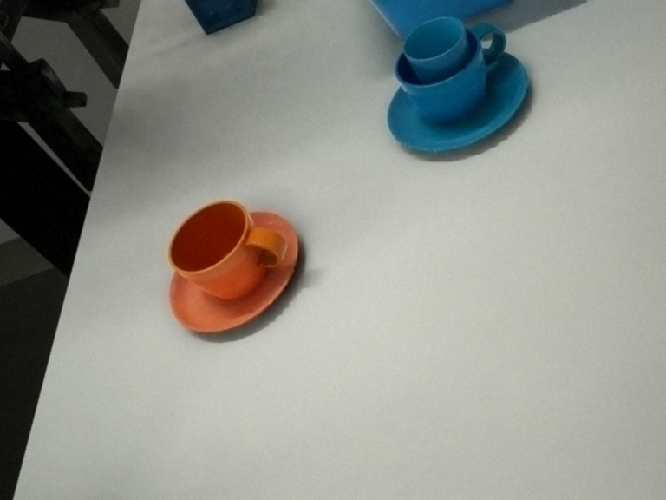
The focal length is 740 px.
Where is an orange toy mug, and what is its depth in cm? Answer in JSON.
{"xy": [235, 249], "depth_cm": 44.7}
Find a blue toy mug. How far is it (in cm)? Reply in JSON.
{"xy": [449, 96], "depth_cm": 47.2}
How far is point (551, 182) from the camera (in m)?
0.436
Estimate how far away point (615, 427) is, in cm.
33.5
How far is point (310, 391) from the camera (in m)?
0.417
